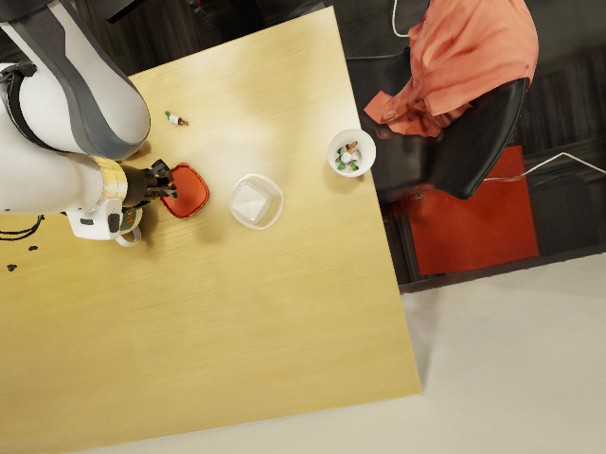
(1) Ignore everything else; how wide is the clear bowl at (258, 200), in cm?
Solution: About 12.6 centimeters
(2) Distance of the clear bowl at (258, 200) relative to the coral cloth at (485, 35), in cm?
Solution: About 51.0 centimeters
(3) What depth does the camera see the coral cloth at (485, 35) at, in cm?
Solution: About 50.4 centimeters
